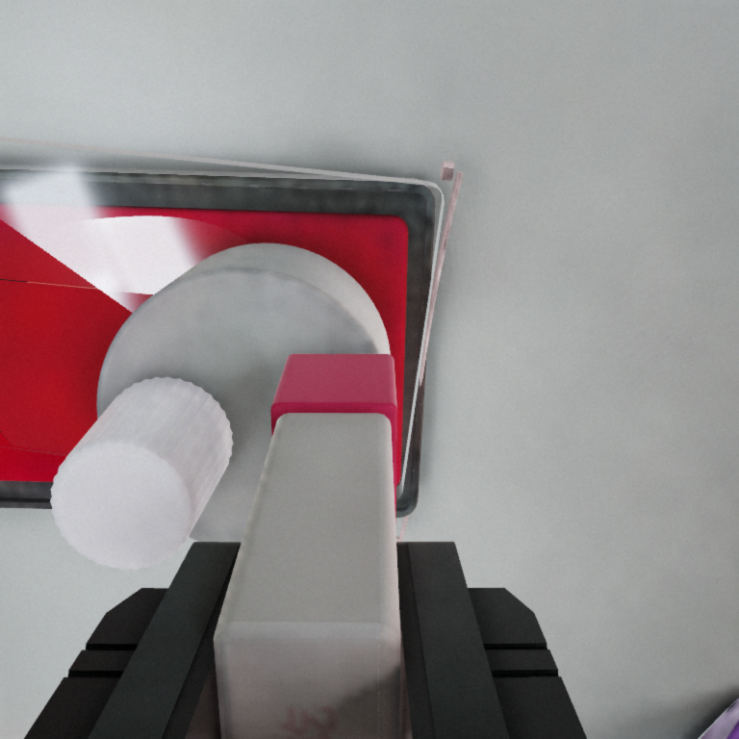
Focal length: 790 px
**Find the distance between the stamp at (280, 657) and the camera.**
2.4 in.

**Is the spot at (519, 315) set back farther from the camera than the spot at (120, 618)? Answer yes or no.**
Yes.

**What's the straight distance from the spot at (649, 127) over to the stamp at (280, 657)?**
6.1 in.

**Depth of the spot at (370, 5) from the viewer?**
6.6 in.

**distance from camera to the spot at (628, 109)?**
6.9 in.

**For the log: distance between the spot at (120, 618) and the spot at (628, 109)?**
6.0 in.

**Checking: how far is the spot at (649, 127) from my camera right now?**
7.0 in.

